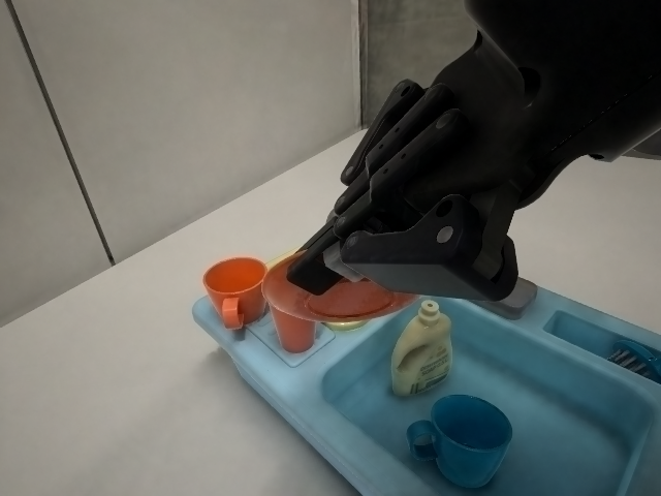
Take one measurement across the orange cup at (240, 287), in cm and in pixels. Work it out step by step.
Real size ≈ 6.6 cm
Edge pixels: (226, 259), (256, 320)
Apparent size = √((256 − 226)² + (320 − 259)²) = 68 px
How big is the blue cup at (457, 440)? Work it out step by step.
Real size ≈ 6.3 cm
Edge pixels: (439, 469), (484, 400)
Apparent size = √((484 − 439)² + (469 − 400)²) = 82 px
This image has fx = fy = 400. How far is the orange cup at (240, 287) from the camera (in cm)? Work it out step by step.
Distance from the camera = focal length × real size ÷ apparent size = 400 × 6.6 ÷ 68 = 38.8 cm
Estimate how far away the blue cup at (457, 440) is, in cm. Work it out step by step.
Distance from the camera = focal length × real size ÷ apparent size = 400 × 6.3 ÷ 82 = 30.7 cm
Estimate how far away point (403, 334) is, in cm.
34.6
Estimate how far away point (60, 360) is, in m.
0.485
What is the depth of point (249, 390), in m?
0.435
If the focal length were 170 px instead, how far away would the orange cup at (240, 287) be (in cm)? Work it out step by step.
Distance from the camera = focal length × real size ÷ apparent size = 170 × 6.6 ÷ 68 = 16.5 cm
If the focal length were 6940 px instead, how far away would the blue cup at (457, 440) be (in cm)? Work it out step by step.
Distance from the camera = focal length × real size ÷ apparent size = 6940 × 6.3 ÷ 82 = 533.2 cm
